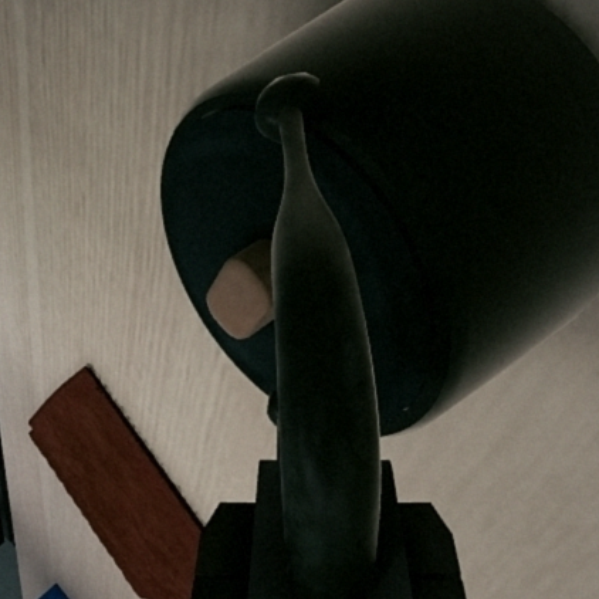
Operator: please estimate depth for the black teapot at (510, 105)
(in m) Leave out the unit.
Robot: 0.135
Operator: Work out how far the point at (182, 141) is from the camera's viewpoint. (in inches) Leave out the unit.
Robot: 5.9
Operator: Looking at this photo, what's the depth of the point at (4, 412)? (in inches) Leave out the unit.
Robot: 21.6
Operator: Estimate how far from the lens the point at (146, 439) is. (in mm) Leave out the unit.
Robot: 400
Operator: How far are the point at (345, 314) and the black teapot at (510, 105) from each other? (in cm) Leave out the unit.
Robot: 7.6
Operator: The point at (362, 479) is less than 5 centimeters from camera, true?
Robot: no
